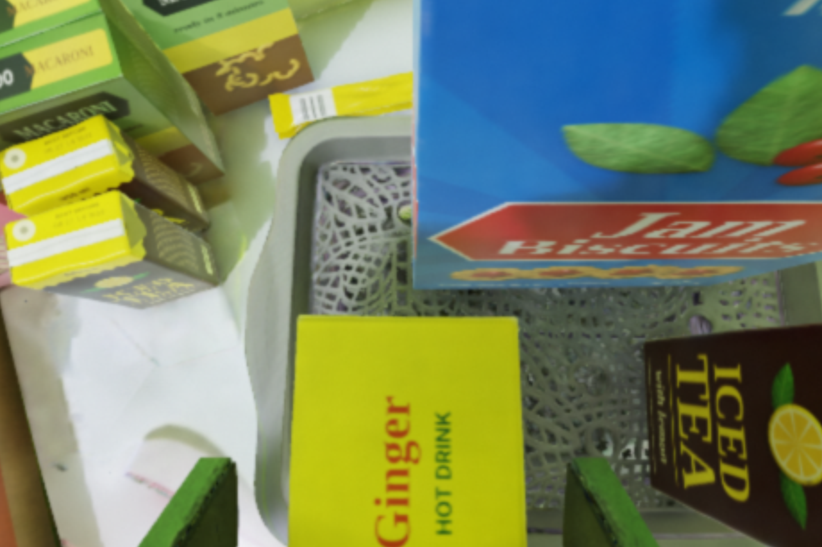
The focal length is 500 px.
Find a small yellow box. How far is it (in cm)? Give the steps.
Position in the image: (395, 524)
Edge pixels: (289, 478), (525, 481)
Size in the image = sqrt((525 - 289)^2 + (481 - 478)^2) = 236 px
Actual size ≈ 4.9 cm
Distance from the camera = focal length * actual size / size in the image = 500 * 4.9 / 236 = 10.4 cm
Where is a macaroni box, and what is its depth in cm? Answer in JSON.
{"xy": [220, 8], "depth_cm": 31.1}
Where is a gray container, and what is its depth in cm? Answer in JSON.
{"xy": [279, 310], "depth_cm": 21.1}
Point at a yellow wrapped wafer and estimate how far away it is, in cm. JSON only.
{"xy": [392, 90], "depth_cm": 39.2}
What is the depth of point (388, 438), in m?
0.105
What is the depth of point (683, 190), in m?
0.091
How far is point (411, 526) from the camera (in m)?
0.102
